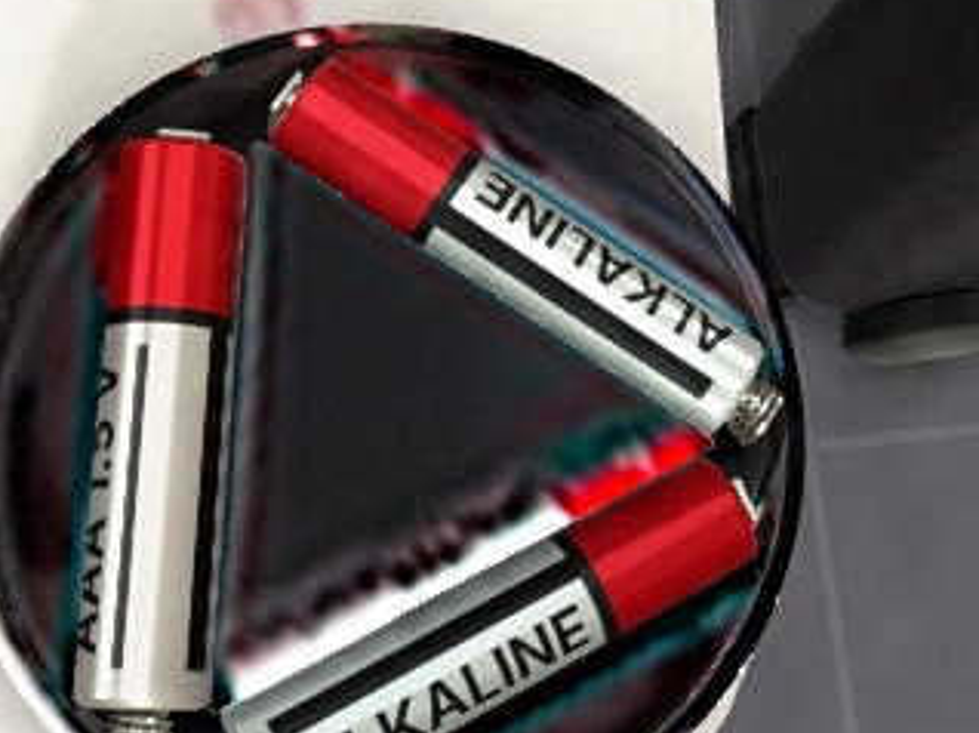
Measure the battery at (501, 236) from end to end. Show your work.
Real span ≈ 4.3 cm
Edge pixels: (289, 95), (741, 396)
Apparent span = √((741 - 289)² + (396 - 95)²) = 543 px
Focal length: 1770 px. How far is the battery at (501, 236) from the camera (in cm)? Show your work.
Distance from the camera = focal length · real span / apparent span = 1770 · 4.3 / 543 = 14.0 cm
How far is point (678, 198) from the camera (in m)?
0.151
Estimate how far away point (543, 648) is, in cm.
13.7
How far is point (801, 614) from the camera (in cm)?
131.9
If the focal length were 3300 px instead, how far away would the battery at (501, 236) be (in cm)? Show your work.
Distance from the camera = focal length · real span / apparent span = 3300 · 4.3 / 543 = 26.1 cm
